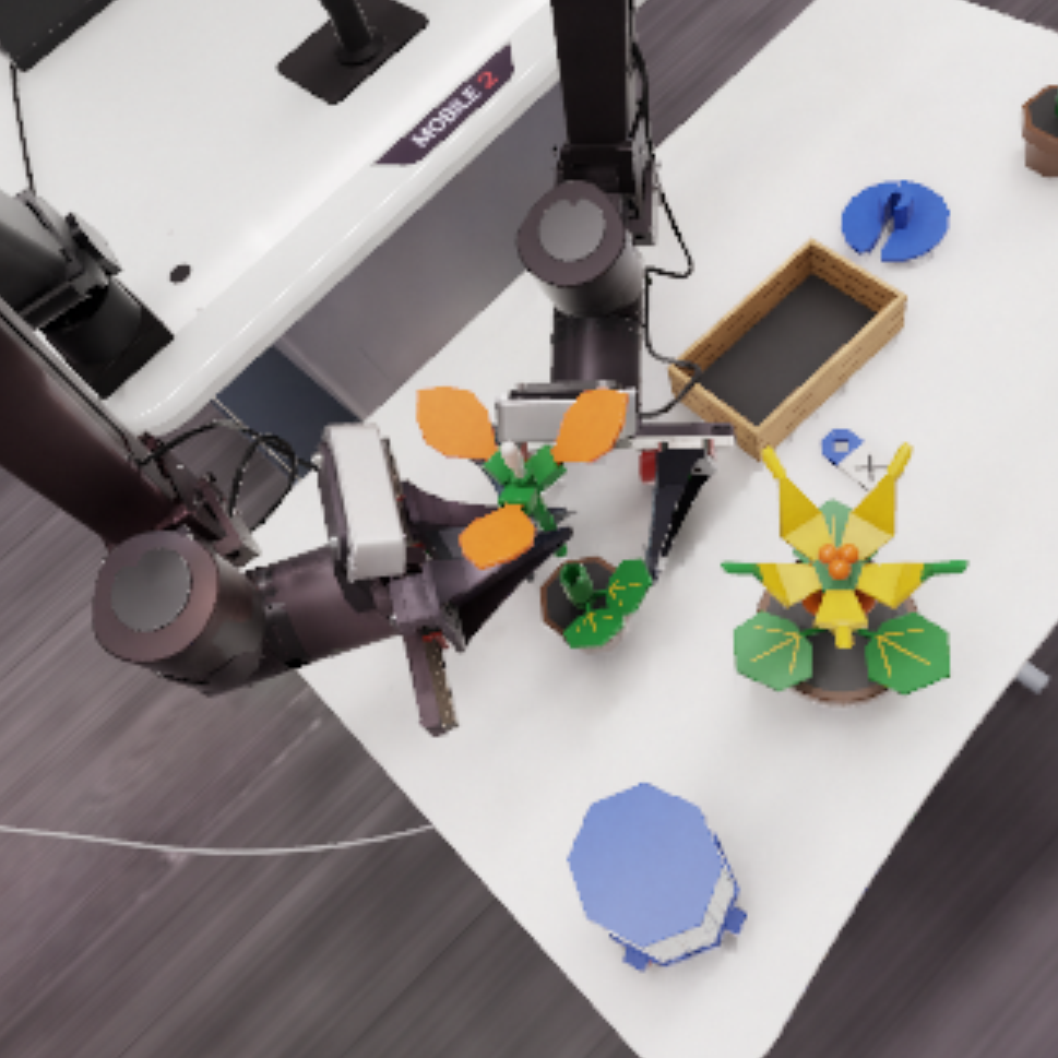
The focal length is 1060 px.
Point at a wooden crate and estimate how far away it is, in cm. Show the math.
Location: (781, 371)
Edge pixels: (743, 295), (835, 392)
Apparent size = √((835 − 743)² + (392 − 295)²) = 134 px
Actual size ≈ 8.8 cm
Distance from the camera = focal length × actual size ÷ apparent size = 1060 × 8.8 ÷ 134 = 69.6 cm
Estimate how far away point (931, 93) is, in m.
0.797
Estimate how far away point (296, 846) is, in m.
1.332
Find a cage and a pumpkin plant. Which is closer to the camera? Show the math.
Cage: pixel (666, 863), depth ≈ 49.0 cm
Pumpkin plant: pixel (836, 656), depth ≈ 56.3 cm
Depths: 49.0 < 56.3
Answer: cage
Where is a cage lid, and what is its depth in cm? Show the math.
Location: (928, 227)
Edge pixels: (841, 221), (949, 221)
Apparent size = 949 − 841 = 108 px
Actual size ≈ 7.1 cm
Distance from the camera = focal length × actual size ÷ apparent size = 1060 × 7.1 ÷ 108 = 69.7 cm
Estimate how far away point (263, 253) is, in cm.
77.3
